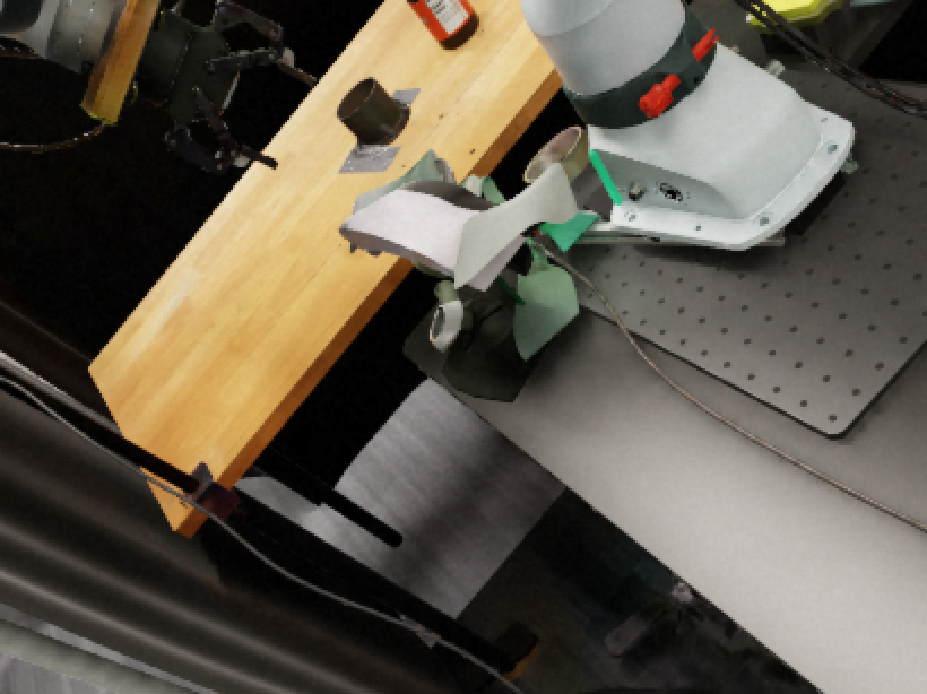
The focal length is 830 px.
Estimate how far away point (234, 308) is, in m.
1.302
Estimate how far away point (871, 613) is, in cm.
54.6
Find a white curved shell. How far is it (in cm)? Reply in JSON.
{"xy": [489, 245], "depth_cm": 70.1}
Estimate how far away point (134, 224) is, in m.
1.750
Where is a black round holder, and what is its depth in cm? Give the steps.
Position in the image: (367, 125)
Edge pixels: (360, 173), (382, 86)
Apparent span = sqrt((382 - 360)**2 + (173 - 86)**2) = 90 px
True span ~ 12.9 cm
Depth = focal length * true span / apparent span = 830 * 12.9 / 90 = 119.0 cm
